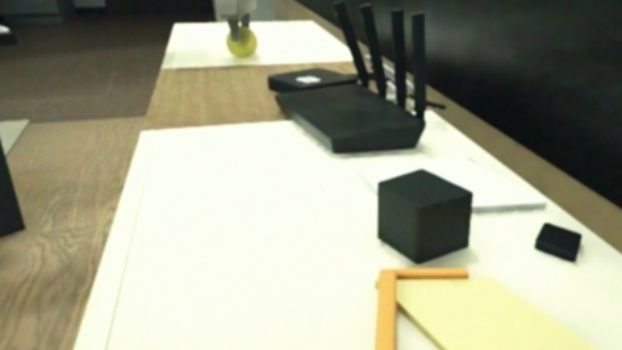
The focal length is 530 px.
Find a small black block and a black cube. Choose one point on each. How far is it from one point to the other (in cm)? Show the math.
Small black block: pixel (559, 238), depth ≈ 42.7 cm
Black cube: pixel (406, 203), depth ≈ 39.3 cm
Offset in the image plane ≈ 12.7 cm
Depth offset = 42.7 − 39.3 = 3.4 cm
Total distance = √(offset in the image plane² + depth offset²) = √(12.7² + 3.4²) = 13.1 cm
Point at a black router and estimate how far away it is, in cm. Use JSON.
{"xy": [334, 128], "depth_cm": 62.2}
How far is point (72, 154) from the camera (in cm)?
168.8
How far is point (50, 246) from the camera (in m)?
1.185
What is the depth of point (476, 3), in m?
0.823
